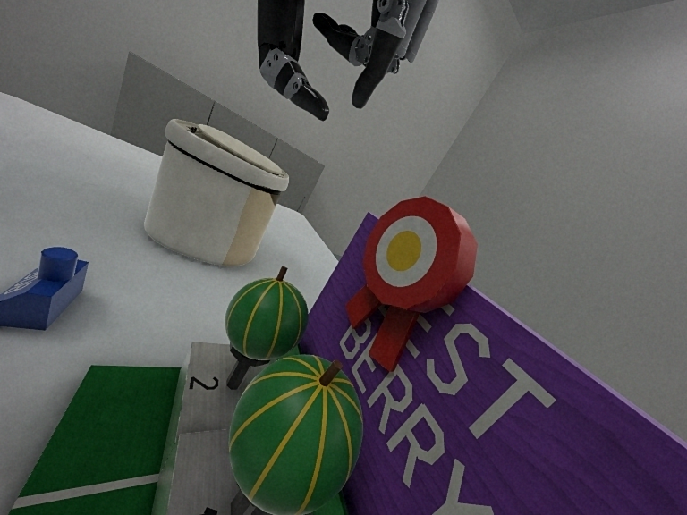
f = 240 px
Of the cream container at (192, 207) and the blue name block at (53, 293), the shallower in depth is the blue name block.
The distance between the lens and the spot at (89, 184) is 30 centimetres.
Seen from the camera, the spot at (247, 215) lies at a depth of 27 centimetres.
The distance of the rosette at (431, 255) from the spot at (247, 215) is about 24 centimetres.
